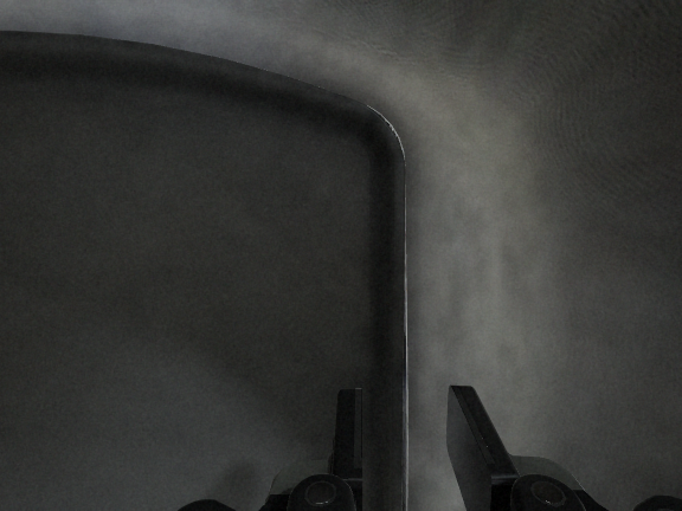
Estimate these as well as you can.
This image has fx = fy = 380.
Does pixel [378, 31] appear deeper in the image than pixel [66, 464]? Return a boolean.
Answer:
false
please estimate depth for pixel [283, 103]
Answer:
137 mm or so.
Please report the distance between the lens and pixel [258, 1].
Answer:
131 mm, roughly.
